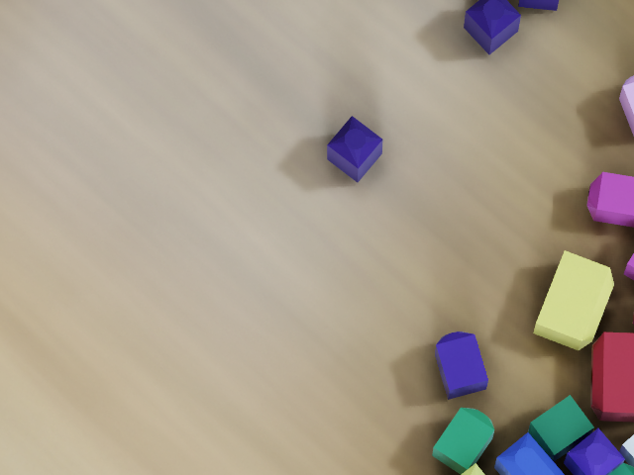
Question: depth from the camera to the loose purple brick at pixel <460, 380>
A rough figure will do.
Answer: Roughly 23 inches

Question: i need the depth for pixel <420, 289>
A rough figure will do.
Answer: Roughly 24 inches

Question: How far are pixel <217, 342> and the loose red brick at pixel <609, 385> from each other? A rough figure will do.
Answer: Roughly 3 inches

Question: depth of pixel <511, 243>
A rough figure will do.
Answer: Roughly 24 inches

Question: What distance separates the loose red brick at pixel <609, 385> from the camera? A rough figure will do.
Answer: Roughly 23 inches

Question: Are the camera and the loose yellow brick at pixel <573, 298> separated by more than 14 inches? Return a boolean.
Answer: True

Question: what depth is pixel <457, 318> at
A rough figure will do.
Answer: Roughly 24 inches

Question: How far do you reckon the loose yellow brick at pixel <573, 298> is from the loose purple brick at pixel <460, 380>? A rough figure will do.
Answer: Roughly 1 inch

